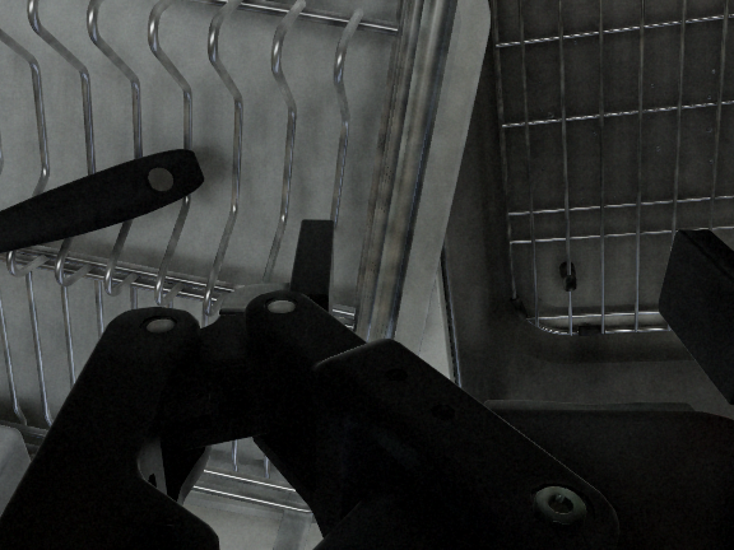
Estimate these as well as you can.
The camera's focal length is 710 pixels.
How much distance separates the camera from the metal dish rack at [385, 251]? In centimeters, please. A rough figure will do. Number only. 22
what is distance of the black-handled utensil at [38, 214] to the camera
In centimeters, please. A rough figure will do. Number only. 30
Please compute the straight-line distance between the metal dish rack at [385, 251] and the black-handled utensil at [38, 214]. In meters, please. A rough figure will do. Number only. 0.17
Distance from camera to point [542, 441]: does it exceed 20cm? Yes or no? No
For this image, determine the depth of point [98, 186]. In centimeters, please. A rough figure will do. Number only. 30
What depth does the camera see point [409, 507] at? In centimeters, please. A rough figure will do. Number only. 8
